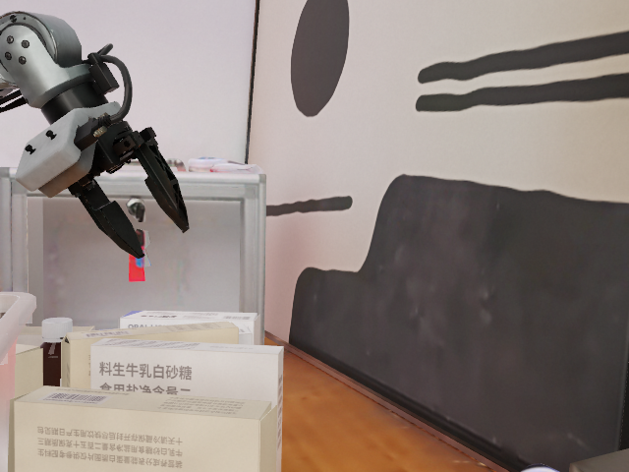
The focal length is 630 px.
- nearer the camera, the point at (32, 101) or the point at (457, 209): point at (32, 101)
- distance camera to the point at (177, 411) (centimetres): 35.8
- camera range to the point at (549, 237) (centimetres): 49.1
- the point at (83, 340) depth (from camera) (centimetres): 52.9
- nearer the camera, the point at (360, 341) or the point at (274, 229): point at (360, 341)
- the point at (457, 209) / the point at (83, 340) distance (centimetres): 35.3
